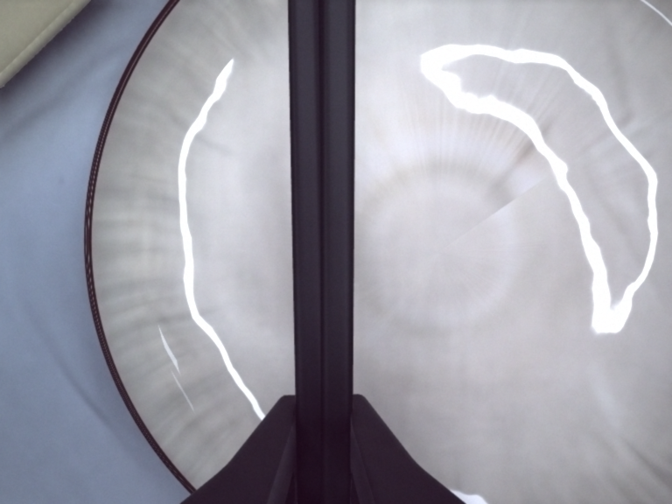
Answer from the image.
For a straight-on approach to the spot at pixel 207,466, what lateral and vertical repositioning does the gripper need first?
3.2 cm left and 3.8 cm down, then it's aligned.
Estimate the sideways and vertical offset of the spot at pixel 10,239 from the gripper's line of sight.
Move the gripper 9.7 cm left and 1.1 cm up.
What move in the plane perpendicular to the gripper's axis makes the tool tip face the spot at pixel 72,54 head-on?
7.3 cm left and 6.4 cm up, then it's aligned.
